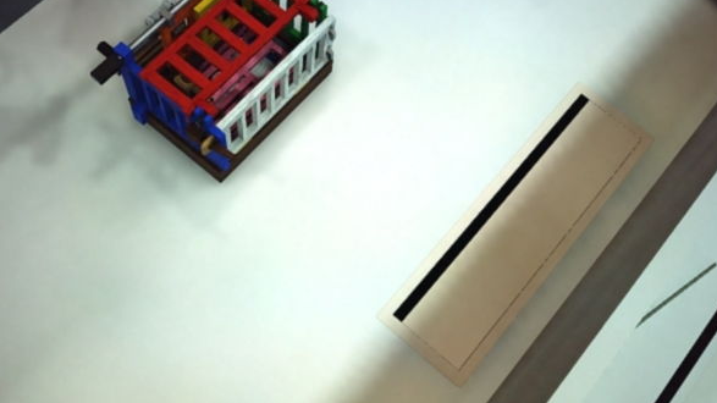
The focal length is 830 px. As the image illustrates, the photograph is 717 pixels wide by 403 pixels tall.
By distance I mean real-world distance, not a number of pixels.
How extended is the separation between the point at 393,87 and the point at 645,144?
316 mm

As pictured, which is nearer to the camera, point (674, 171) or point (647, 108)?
point (674, 171)

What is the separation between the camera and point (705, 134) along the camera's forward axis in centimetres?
87.1

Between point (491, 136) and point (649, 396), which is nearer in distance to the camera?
point (649, 396)

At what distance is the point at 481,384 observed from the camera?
2.923ft

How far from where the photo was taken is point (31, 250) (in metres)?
0.90

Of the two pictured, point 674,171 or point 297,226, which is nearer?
point 674,171

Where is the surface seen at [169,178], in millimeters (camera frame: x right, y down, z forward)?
(-213, -26, 942)

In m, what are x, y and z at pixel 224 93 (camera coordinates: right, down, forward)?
(-0.156, -0.126, 0.968)

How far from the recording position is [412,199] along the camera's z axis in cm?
96.0

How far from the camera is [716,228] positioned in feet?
3.22

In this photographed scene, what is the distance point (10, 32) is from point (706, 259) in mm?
861

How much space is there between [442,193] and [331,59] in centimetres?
20.2

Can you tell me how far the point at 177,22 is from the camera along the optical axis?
0.89m

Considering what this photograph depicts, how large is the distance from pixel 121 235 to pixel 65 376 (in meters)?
0.16

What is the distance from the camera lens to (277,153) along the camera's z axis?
3.168 feet

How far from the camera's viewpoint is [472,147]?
39.06 inches
